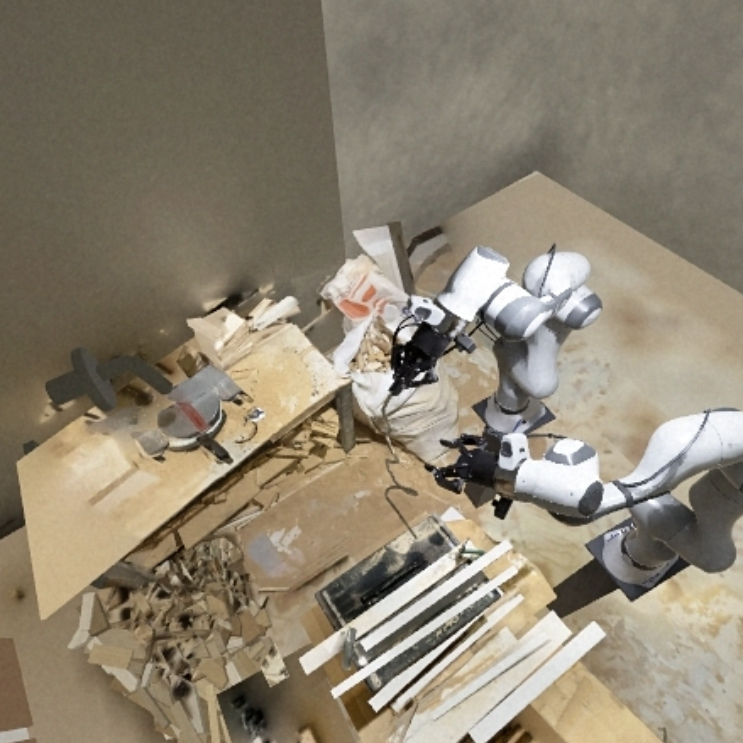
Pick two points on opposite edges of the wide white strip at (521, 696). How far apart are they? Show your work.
Real size ≈ 55.5 cm
Endpoints: (473, 739), (599, 628)
Size in pixels = √((599 - 473)² + (739 - 628)²) = 168 px
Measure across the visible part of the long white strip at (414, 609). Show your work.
Real size ≈ 56.8 cm
Endpoints: (363, 646), (509, 543)
Size in pixels = √((509 - 363)² + (646 - 543)²) = 179 px
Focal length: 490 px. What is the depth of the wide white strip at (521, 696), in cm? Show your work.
Depth = focal length × real size / size in pixels = 490 × 55.5 / 168 = 161.9 cm
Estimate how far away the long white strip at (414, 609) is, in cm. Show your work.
Depth = focal length × real size / size in pixels = 490 × 56.8 / 179 = 155.5 cm
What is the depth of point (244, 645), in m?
2.268
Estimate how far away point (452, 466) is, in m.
1.069
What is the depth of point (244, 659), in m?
2.162
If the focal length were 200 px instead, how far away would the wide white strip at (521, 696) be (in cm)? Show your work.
Depth = focal length × real size / size in pixels = 200 × 55.5 / 168 = 66.1 cm
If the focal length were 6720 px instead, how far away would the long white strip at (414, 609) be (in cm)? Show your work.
Depth = focal length × real size / size in pixels = 6720 × 56.8 / 179 = 2132.4 cm
